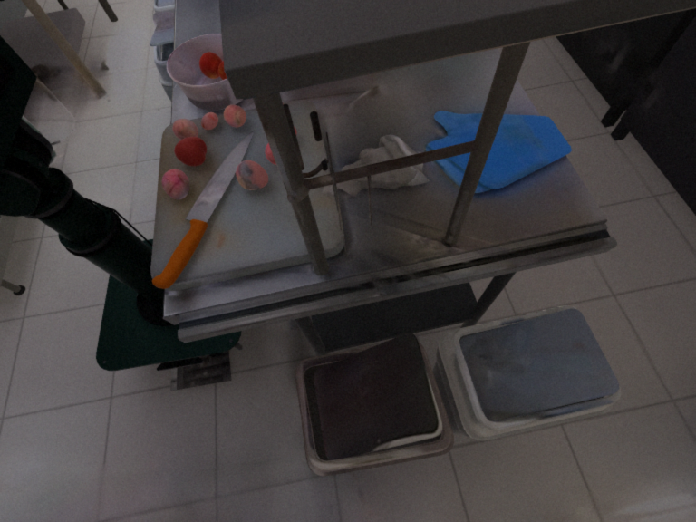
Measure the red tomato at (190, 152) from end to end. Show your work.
Physical size ≈ 5.4 cm
Endpoints: (190, 137), (190, 165)
Size in the image = 165 - 137 = 28 px
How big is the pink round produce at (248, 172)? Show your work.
Physical size ≈ 6.0 cm
Endpoints: (239, 163), (263, 187)
Size in the image = √((263 - 239)² + (187 - 163)²) = 34 px
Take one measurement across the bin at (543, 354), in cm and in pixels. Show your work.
Physical size ≈ 24.3 cm
Endpoints: (512, 317), (537, 428)
Size in the image = √((537 - 512)² + (428 - 317)²) = 114 px
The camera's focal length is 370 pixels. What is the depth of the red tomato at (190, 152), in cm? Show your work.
Depth = focal length · physical size / size in the image = 370 · 5.4 / 28 = 71.4 cm
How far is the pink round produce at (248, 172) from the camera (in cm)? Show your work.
Depth = focal length · physical size / size in the image = 370 · 6.0 / 34 = 65.3 cm
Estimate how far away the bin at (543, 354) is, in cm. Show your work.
Depth = focal length · physical size / size in the image = 370 · 24.3 / 114 = 78.9 cm
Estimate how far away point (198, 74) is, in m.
0.92
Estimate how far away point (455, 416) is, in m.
0.91
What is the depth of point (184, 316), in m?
0.63
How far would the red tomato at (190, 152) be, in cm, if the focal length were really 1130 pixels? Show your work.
Depth = focal length · physical size / size in the image = 1130 · 5.4 / 28 = 217.9 cm
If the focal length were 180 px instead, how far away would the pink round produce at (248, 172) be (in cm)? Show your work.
Depth = focal length · physical size / size in the image = 180 · 6.0 / 34 = 31.8 cm
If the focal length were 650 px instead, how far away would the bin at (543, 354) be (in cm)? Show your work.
Depth = focal length · physical size / size in the image = 650 · 24.3 / 114 = 138.6 cm
